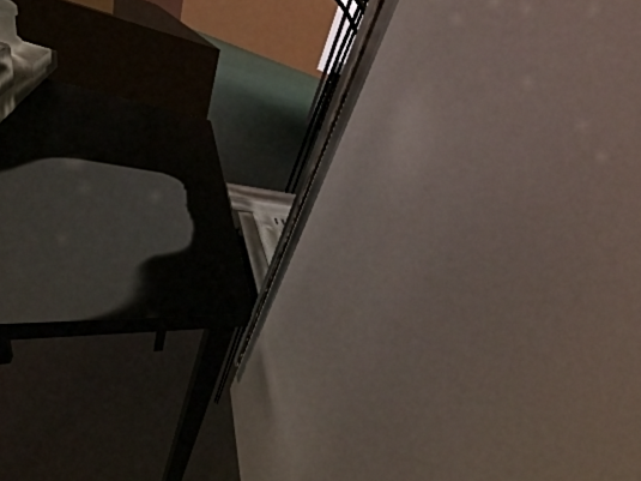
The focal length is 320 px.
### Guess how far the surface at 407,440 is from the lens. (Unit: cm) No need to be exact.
13 cm

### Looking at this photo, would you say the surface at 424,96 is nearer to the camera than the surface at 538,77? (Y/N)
N

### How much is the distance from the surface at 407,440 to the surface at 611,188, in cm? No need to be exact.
12 cm

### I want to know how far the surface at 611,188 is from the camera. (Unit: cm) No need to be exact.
8 cm

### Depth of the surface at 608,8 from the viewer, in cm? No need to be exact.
8 cm

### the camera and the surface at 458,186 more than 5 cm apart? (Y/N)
Y

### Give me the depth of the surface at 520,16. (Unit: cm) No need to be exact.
10 cm

